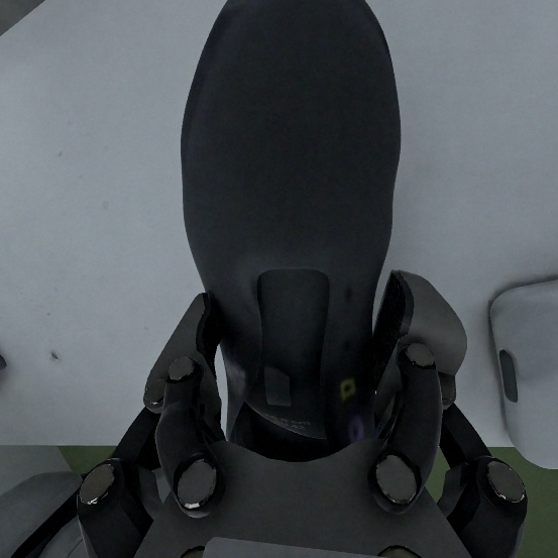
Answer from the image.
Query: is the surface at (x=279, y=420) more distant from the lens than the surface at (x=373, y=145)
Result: Yes.
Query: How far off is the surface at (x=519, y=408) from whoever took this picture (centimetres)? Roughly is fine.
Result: 18 centimetres.
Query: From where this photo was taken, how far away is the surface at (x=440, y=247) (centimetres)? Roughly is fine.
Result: 19 centimetres.
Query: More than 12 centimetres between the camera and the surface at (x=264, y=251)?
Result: No.
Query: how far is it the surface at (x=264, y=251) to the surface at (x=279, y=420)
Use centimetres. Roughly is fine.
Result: 9 centimetres.
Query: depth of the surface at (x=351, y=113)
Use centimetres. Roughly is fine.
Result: 7 centimetres.
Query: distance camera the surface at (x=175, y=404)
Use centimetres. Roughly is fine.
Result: 7 centimetres.
